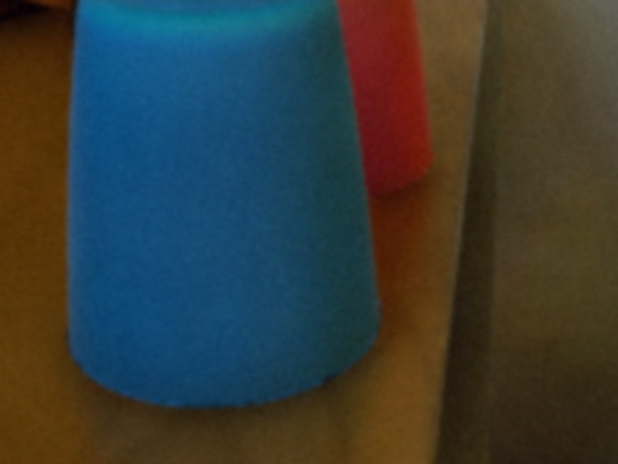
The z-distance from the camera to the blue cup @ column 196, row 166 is 21.2 centimetres.
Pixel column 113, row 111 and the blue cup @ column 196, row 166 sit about 2.0 centimetres from each other.
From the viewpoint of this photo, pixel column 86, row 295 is 23.6 centimetres away.
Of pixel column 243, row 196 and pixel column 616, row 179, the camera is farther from pixel column 616, row 179.
